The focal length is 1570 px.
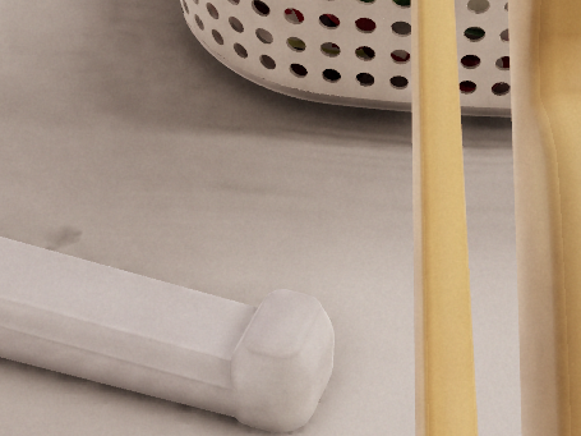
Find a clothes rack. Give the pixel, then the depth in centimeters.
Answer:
(98, 342), 42.1 centimeters

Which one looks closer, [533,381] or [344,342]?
[533,381]

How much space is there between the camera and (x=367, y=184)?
0.501 meters

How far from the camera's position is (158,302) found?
42.9cm

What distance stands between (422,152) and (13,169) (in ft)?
1.165

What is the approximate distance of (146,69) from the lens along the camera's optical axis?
54.8 cm

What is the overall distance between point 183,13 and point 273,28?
3.08 inches

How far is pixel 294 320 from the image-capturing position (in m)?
0.414

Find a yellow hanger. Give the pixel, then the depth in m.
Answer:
(579,391), 0.053 m

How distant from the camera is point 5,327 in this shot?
1.402ft

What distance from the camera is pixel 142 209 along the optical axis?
1.604ft

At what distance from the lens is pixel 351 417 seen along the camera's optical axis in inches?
16.60

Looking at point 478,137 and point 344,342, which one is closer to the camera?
point 344,342

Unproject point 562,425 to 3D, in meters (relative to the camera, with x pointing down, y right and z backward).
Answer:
(0.007, 0.009, -0.053)

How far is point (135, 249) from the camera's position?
1.555 ft

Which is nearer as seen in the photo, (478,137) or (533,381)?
(533,381)

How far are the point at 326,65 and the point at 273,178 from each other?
0.042 m

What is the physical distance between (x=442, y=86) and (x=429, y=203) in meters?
0.022

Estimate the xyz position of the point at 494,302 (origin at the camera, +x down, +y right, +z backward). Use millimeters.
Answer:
(25, 60, -458)
